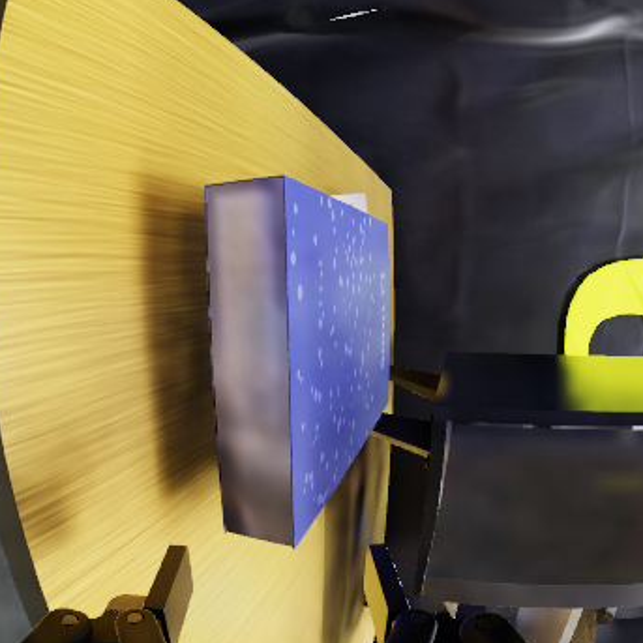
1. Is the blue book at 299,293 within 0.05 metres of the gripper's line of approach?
nope
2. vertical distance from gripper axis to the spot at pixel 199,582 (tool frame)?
down by 0.081 metres
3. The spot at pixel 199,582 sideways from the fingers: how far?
left by 0.050 metres
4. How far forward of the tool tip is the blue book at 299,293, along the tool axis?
about 0.043 metres
